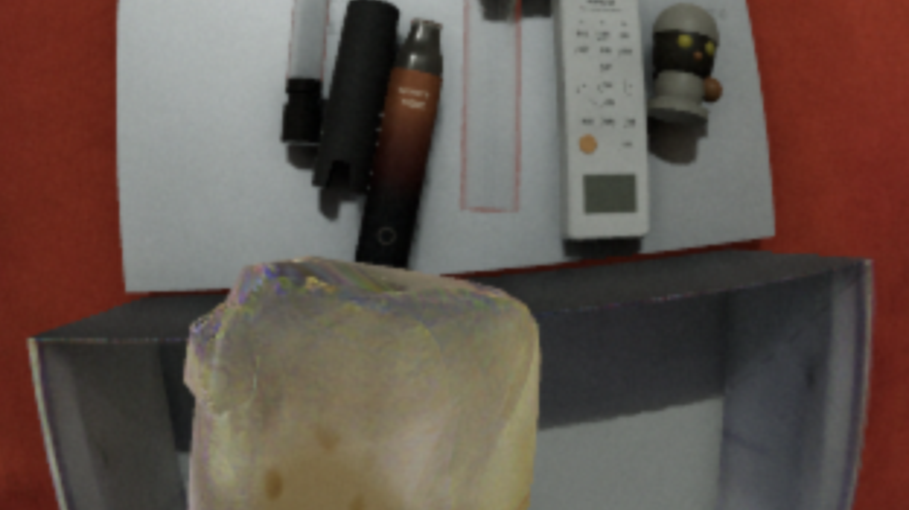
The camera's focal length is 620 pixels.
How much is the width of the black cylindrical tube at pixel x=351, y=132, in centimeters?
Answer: 2.6 centimeters
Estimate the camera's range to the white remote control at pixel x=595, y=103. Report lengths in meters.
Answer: 0.290 meters
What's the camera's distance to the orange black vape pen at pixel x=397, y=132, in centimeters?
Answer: 28.3 centimeters
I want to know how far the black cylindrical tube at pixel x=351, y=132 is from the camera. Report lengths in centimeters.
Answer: 27.5 centimeters
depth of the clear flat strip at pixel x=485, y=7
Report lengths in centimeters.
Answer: 28.0 centimeters
